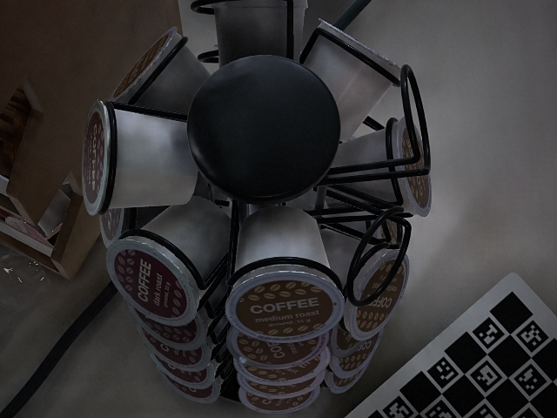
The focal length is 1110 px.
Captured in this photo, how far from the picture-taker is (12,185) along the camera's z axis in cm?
62.1

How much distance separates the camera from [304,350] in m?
0.53

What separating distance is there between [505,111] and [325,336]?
375 mm

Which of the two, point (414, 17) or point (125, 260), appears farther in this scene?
point (414, 17)

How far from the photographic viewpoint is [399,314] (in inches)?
31.18

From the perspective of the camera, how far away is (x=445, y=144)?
83.3cm

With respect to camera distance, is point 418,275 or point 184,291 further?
point 418,275

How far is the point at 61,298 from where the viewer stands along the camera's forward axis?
0.79 metres

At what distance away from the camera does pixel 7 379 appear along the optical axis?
2.542ft

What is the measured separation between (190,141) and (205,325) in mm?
116

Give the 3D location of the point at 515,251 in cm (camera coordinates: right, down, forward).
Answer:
(17.2, 3.1, 80.8)

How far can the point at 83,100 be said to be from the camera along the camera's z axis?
65.0 cm

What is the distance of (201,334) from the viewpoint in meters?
0.55

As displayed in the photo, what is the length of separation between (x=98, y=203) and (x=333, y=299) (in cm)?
10.8

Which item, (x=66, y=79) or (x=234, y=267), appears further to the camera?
(x=66, y=79)

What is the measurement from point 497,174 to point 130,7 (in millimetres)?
319

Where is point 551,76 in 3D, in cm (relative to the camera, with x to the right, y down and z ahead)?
(20.9, -10.2, 85.2)

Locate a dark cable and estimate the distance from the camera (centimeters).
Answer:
[63, 340], 75.5 centimeters
